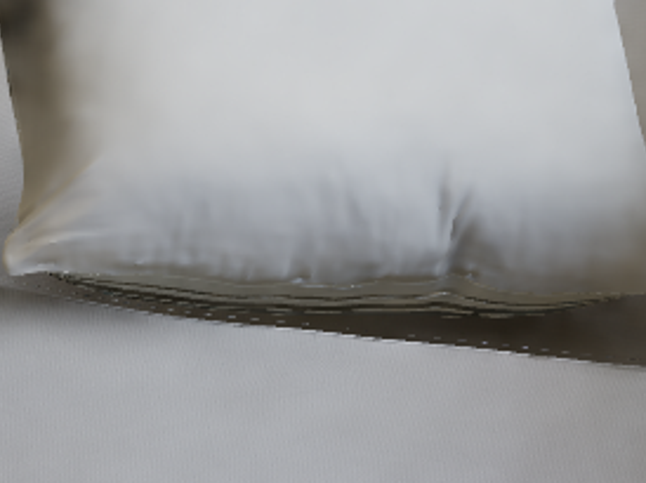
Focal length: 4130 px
Query: Can you tell how far the spot at [357, 269] is from the camera? No need to be exact.
Result: Approx. 8 feet
Query: Any idea how far the spot at [109, 1] is from the spot at [590, 142]? No need to be exact.
Result: Approx. 1 foot
Query: please estimate depth for the spot at [515, 307]
No need to be exact.
Result: Approx. 8 feet
Query: The spot at [187, 241] — depth? No need to be exact.
Result: Approx. 8 feet
Query: Find the depth of the spot at [378, 123]. No need to be exact.
Result: Approx. 8 feet
